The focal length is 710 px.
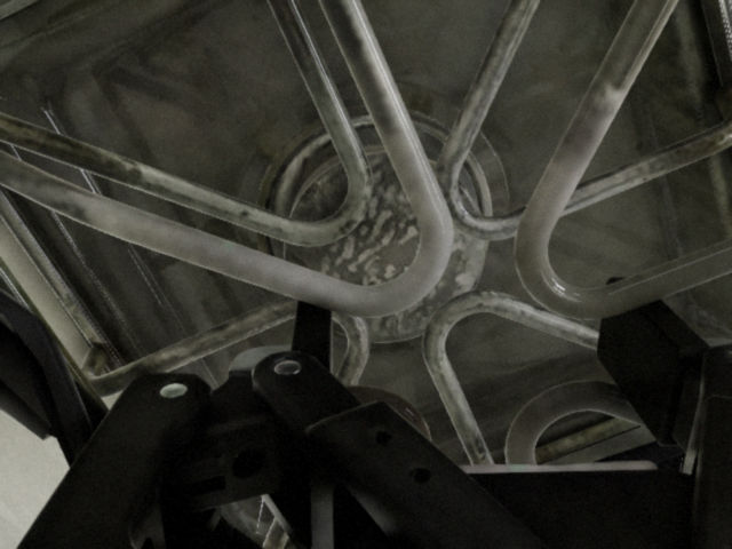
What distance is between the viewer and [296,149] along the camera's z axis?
0.779ft

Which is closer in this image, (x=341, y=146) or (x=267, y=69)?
(x=341, y=146)

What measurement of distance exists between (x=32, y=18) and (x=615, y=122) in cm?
18.7

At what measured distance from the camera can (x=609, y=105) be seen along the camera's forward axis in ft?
0.429

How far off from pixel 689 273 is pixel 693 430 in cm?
3.9

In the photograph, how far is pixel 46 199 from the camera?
133mm

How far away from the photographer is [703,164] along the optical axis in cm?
23.4

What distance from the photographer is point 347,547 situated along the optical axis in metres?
0.104

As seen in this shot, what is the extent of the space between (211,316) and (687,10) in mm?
188

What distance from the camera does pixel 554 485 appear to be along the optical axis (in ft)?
0.318

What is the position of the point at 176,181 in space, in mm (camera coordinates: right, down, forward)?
(-50, -25, 187)

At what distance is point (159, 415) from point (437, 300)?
0.136m

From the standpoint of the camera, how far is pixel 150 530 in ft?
0.314

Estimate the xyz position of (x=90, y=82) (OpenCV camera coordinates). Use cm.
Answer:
(-8.9, -6.2, 22.9)

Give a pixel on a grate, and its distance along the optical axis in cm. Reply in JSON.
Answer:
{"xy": [148, 227], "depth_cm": 13.7}

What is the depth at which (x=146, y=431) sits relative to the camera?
10.3cm

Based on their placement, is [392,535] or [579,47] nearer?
[392,535]

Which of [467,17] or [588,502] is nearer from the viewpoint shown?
[588,502]
